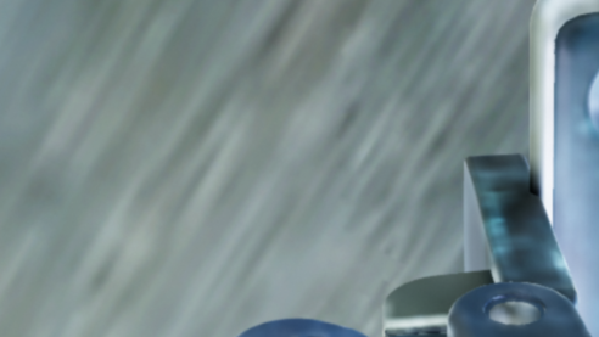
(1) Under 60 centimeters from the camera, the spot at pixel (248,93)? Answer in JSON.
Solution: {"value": true}
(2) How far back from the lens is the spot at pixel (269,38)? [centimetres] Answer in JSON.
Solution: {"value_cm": 26.3}
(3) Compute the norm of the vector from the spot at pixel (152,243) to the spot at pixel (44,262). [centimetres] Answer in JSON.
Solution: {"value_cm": 2.2}
